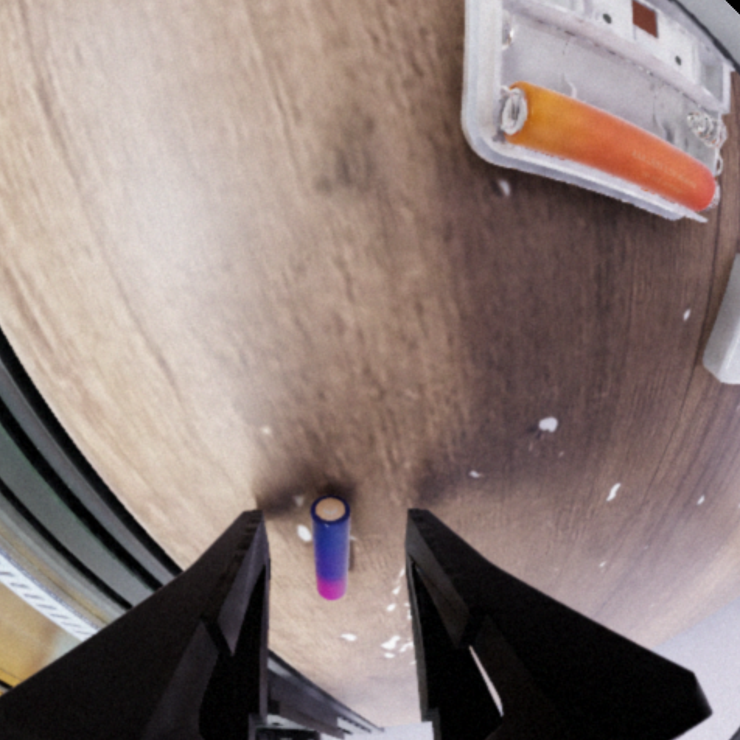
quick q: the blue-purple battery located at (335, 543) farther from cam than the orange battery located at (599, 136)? Yes
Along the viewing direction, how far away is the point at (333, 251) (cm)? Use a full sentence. Relative to the camera, the point at (333, 251) sits at a depth of 6.6 centimeters.
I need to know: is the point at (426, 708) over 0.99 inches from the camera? Yes
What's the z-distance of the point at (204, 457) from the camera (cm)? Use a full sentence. The point at (204, 457) sits 8.7 centimeters from the camera.
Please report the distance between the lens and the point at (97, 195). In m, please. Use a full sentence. Along the camera's viewing axis, the point at (97, 195) is 0.054 meters out.
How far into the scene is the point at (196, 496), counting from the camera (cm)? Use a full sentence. Relative to the camera, the point at (196, 496) sits at a depth of 9.4 centimeters.
